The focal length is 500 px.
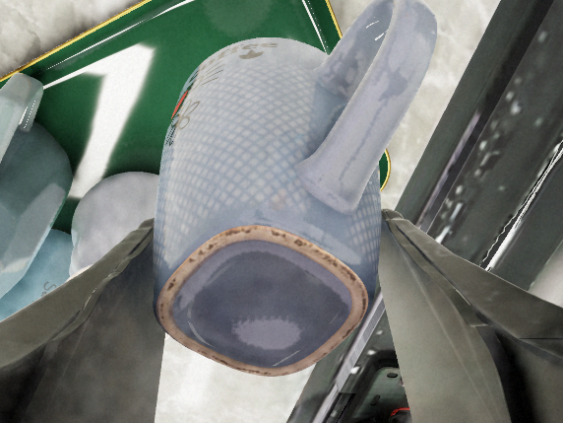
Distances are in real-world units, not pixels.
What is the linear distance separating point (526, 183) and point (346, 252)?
339 millimetres

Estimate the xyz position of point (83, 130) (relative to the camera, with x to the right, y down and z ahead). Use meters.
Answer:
(-0.129, -0.052, 0.322)

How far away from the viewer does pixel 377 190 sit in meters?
0.130

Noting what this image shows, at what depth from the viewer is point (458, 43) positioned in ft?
1.073

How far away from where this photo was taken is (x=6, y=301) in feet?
0.956

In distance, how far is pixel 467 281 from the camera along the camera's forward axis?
9.2cm

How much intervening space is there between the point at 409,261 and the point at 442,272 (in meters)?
0.012

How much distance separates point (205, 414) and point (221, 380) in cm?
5.0

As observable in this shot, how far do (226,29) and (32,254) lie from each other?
171mm

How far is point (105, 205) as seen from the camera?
1.032 ft

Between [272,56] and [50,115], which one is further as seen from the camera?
[50,115]

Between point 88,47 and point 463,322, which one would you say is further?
point 88,47

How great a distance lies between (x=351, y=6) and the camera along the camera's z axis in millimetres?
307

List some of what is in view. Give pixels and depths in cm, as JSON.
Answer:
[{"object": "small grey blue mug", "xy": [235, 150], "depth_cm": 11.2}]

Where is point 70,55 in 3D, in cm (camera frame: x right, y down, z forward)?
(-12.6, -9.3, 29.6)

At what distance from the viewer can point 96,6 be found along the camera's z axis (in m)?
0.289

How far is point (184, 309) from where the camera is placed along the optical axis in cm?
11.1

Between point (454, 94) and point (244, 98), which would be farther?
point (454, 94)
